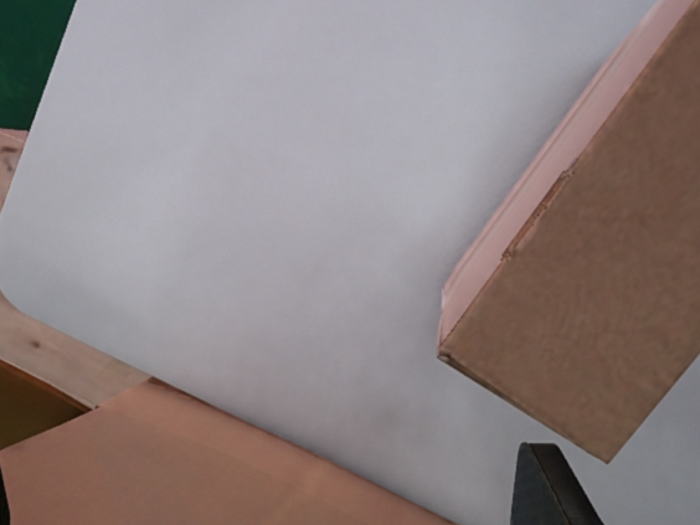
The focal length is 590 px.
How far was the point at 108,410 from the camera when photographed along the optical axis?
36.2 cm

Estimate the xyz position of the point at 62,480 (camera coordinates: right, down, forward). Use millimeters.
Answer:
(-131, 100, 269)

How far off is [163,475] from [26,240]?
0.23 meters

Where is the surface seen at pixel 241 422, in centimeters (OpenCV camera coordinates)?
(-7.5, 11.1, 41.0)

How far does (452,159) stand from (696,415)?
222 millimetres

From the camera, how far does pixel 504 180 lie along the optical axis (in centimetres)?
38.2

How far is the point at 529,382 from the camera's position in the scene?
0.15 meters

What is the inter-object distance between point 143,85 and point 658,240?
1.203 ft

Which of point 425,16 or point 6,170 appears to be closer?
point 425,16

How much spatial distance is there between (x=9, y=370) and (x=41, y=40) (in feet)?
3.34

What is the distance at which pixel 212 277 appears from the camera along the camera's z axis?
41.2cm

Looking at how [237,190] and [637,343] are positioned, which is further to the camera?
[237,190]

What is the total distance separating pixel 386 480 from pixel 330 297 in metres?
0.13

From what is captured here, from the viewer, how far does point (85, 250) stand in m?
0.42

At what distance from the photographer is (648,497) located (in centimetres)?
37.9

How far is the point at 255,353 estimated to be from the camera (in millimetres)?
410

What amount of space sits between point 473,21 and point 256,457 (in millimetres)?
308

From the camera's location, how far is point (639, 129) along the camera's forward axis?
142 millimetres

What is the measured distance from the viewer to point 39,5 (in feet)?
3.79

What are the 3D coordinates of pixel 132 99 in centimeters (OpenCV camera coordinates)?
(-15.3, -11.4, 41.4)

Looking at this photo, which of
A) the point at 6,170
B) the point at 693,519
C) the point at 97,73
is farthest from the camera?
the point at 6,170

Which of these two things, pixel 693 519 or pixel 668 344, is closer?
pixel 668 344

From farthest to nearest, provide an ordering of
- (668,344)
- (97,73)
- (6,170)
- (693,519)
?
(6,170) → (97,73) → (693,519) → (668,344)
